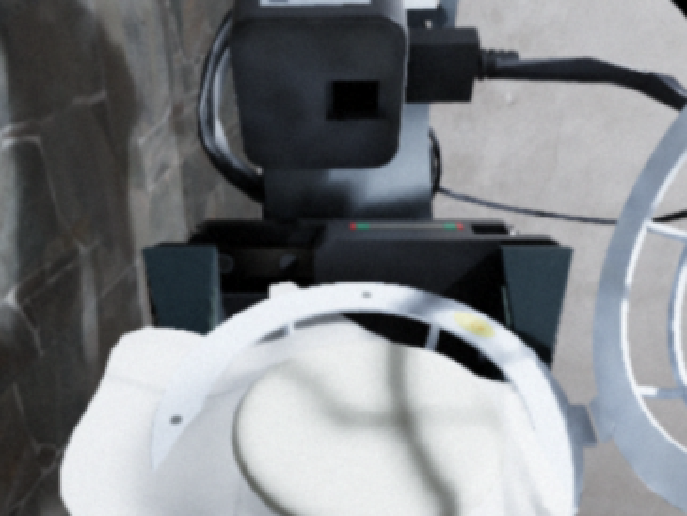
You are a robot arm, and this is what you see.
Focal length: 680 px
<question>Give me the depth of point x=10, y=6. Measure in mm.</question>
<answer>Approx. 591 millimeters</answer>
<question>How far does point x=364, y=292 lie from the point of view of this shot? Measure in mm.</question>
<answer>Approx. 170 millimeters</answer>
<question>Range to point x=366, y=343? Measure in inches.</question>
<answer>Approx. 5.8 inches</answer>
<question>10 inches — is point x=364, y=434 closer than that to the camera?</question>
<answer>Yes</answer>
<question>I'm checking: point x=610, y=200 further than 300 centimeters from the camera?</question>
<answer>No</answer>
